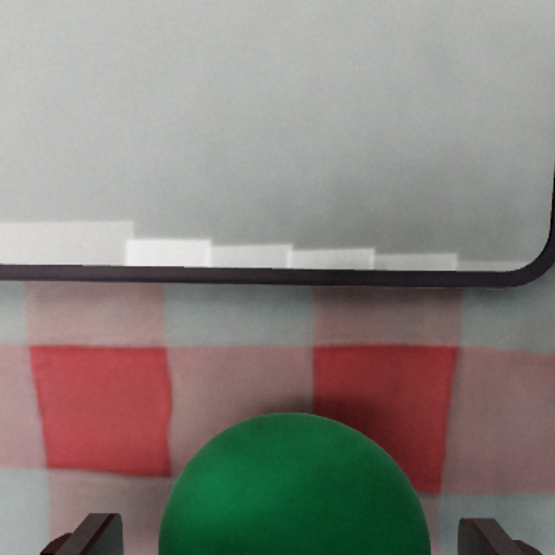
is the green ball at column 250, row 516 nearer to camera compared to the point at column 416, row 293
Yes
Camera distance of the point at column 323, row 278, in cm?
~16.3 centimetres
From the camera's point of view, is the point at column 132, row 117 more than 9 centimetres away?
Yes
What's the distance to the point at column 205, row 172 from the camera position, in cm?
~16.4 centimetres
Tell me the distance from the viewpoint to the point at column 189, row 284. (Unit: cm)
~16.8 centimetres
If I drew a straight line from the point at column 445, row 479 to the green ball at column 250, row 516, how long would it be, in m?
~0.076 metres
